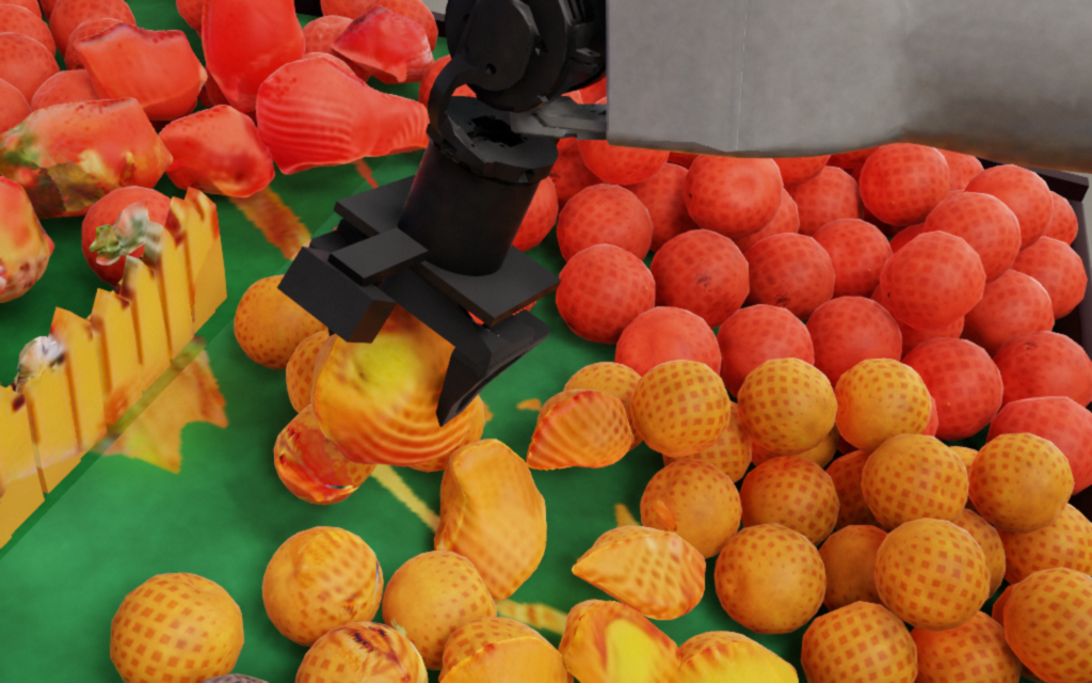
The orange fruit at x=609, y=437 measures 6.4 centimeters across.
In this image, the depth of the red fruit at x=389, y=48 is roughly 107.5 centimeters.
